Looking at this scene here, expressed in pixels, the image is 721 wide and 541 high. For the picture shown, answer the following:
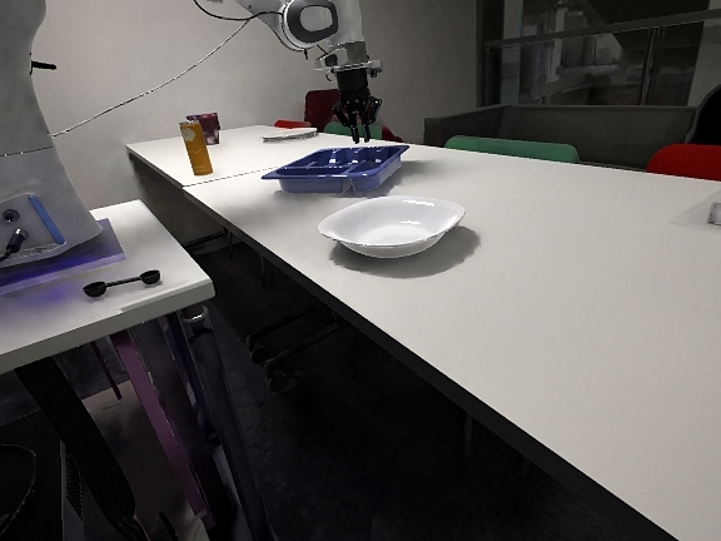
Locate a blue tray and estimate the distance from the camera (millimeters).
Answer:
(316, 172), 1005 millimeters

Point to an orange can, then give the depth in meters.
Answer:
(192, 137), 1.245 meters

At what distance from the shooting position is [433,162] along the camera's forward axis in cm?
113.2

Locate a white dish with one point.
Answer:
(389, 238)

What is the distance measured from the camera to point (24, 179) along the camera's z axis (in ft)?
2.01

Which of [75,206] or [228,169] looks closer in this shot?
[75,206]

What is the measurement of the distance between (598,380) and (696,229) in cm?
39.2

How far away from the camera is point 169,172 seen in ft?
4.65

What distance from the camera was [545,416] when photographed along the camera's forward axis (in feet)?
0.98

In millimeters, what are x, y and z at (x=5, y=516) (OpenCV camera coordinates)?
(-558, 389, 690)

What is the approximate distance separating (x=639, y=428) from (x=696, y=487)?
0.05 metres

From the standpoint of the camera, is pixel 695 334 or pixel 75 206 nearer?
pixel 695 334

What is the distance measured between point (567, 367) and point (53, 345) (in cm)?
53.0

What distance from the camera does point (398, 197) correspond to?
72.1 centimetres

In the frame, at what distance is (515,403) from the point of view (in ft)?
1.03

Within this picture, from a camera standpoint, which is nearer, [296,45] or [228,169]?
[296,45]

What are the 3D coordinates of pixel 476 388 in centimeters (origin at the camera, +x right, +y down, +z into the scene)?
(9.7, 9.8, 33.5)

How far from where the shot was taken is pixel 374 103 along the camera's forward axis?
3.289 feet

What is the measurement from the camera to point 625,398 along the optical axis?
0.30 m

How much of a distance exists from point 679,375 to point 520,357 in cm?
12.4
